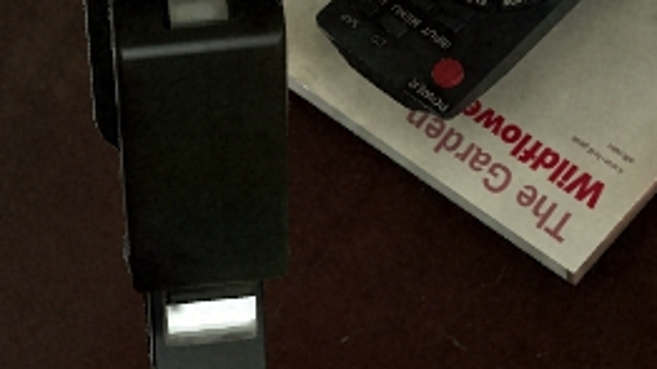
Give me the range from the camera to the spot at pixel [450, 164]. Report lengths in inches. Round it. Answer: 20 in
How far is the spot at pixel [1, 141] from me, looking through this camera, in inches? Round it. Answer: 21 in
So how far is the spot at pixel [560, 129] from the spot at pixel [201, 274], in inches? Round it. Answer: 8 in
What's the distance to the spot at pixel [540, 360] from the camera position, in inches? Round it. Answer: 19 in
